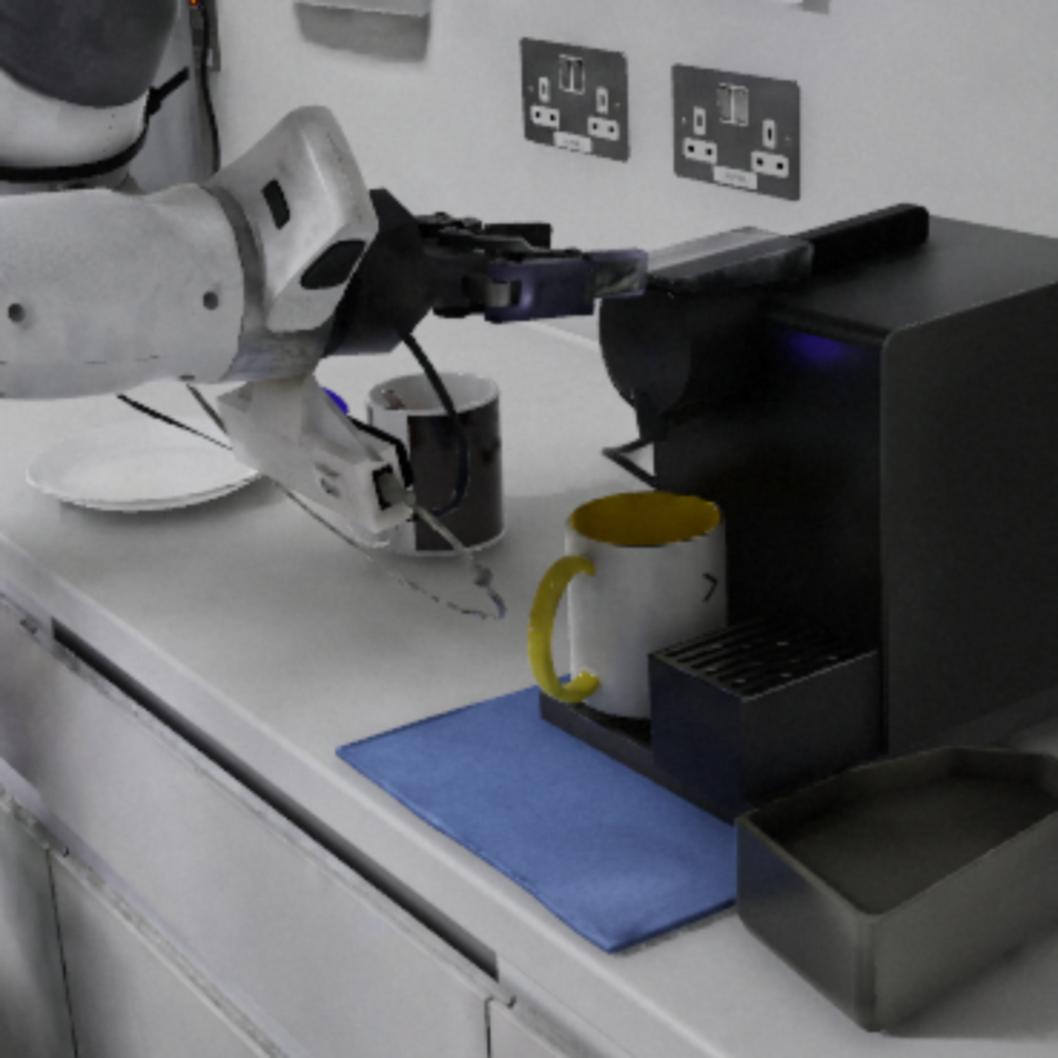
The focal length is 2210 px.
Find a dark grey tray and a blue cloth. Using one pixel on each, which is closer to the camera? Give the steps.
Dark grey tray: pixel (841, 875), depth ~ 95.2 cm
Blue cloth: pixel (451, 775), depth ~ 114.6 cm
Comparison: 95.2 < 114.6
Closer: dark grey tray
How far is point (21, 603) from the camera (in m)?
1.613
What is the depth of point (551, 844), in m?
1.071
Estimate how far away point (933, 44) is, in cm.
144.7
